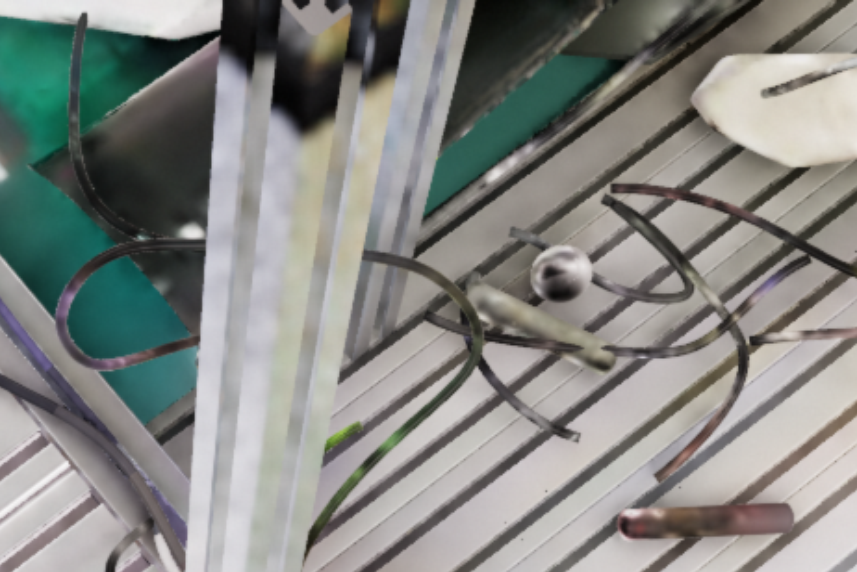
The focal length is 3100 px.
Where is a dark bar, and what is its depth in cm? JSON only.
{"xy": [774, 519], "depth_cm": 157.9}
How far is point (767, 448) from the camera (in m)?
1.607
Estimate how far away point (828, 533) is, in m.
1.595
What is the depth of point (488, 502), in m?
1.588
